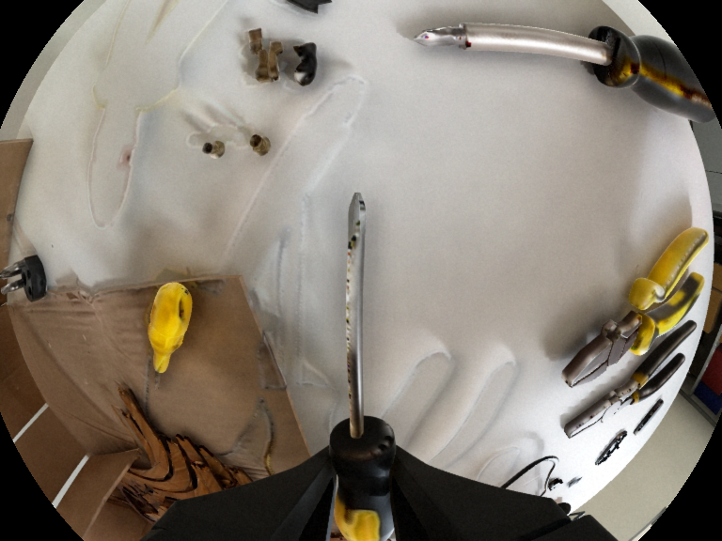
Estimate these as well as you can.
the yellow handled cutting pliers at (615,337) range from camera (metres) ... 0.081
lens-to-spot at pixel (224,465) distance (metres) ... 0.118
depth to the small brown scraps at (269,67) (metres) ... 0.061
